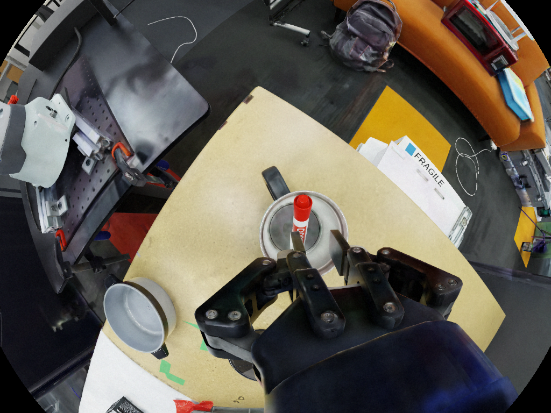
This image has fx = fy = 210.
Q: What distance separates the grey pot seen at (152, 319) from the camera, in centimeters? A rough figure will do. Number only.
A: 30
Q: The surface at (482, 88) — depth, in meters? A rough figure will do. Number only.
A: 0.67
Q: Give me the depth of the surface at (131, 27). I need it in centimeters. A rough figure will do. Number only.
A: 33
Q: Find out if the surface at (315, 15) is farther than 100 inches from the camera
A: No
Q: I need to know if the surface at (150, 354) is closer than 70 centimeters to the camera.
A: Yes
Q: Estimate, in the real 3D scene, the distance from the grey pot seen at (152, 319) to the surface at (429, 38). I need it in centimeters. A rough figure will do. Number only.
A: 160
